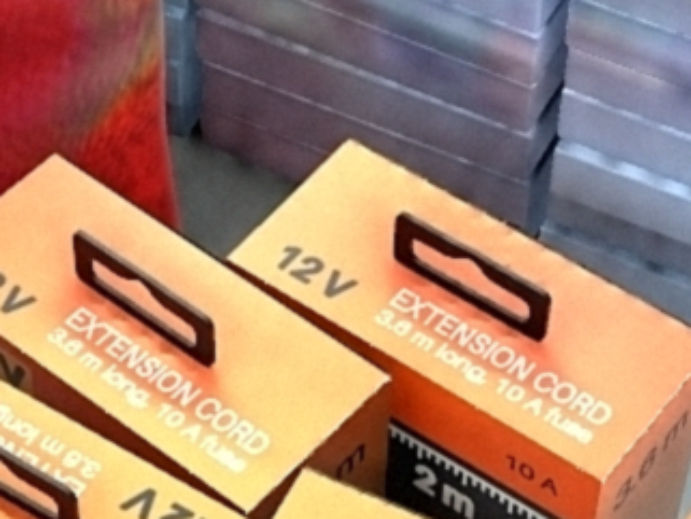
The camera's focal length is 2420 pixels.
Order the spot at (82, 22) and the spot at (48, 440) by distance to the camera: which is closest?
The spot at (48, 440).
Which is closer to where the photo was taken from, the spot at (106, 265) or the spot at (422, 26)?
The spot at (106, 265).
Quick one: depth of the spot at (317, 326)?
555 millimetres.
